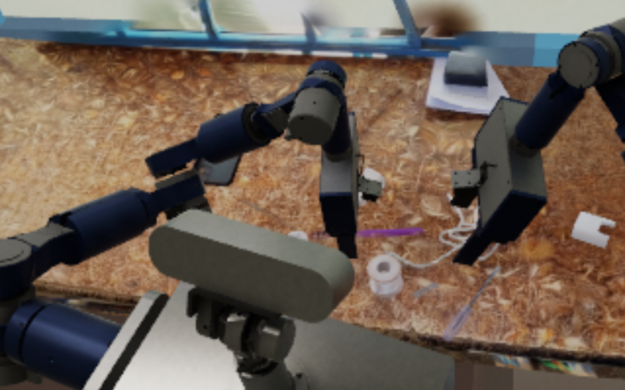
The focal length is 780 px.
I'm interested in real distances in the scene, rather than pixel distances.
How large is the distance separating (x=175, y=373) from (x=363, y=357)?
0.174m

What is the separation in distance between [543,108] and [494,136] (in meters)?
0.111

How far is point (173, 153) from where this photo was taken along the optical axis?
3.551 feet

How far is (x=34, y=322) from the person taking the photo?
83.4cm

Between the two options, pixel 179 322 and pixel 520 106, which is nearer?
pixel 179 322

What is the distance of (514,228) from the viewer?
2.997 ft

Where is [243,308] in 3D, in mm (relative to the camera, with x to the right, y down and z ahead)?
(-50, 83, 569)

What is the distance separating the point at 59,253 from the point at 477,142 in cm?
53.5

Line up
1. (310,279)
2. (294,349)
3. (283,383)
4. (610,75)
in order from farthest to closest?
1. (610,75)
2. (294,349)
3. (283,383)
4. (310,279)

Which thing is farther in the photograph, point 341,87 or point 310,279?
point 341,87

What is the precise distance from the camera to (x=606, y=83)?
0.835 m

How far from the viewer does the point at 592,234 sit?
119.5cm

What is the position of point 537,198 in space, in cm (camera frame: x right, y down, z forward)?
(25.0, 0.5, 87.0)

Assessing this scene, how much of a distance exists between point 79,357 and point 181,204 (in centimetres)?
33.6

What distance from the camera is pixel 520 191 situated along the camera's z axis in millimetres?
870

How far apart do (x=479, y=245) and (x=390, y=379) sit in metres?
0.349

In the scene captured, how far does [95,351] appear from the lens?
801 millimetres

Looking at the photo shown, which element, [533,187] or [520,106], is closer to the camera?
[533,187]

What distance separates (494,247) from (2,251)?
0.725 meters

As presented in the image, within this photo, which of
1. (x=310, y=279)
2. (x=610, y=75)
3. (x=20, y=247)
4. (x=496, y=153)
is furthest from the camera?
(x=496, y=153)

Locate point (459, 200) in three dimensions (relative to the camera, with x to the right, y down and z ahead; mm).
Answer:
(201, 8, 1073)

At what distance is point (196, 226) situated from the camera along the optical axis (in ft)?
1.921

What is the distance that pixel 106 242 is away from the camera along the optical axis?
96.3 cm
